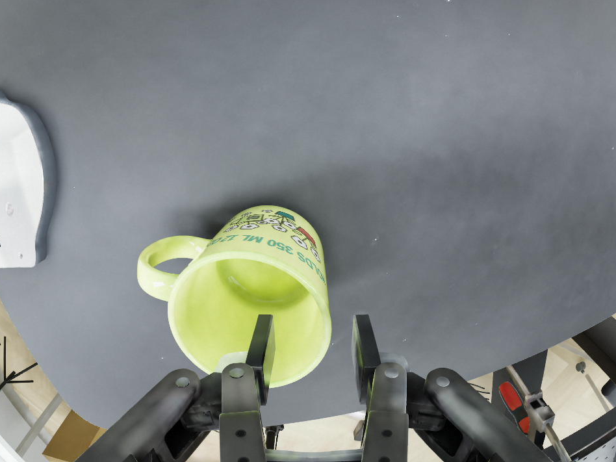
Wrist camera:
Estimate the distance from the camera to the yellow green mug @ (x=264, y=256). Around 5.6 inches
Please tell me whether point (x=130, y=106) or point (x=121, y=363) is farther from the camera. Point (x=121, y=363)
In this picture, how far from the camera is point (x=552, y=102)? Around 7.9 inches
